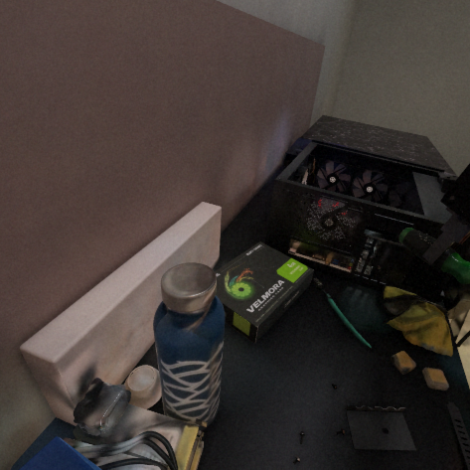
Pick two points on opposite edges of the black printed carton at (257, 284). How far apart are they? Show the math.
True size ≈ 16.0 cm
Opposite edges: (231, 260), (285, 310)
Size in the image = √((285 − 231)² + (310 − 260)²) = 74 px
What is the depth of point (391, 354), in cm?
53.9
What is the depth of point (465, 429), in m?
0.437
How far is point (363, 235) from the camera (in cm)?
62.6
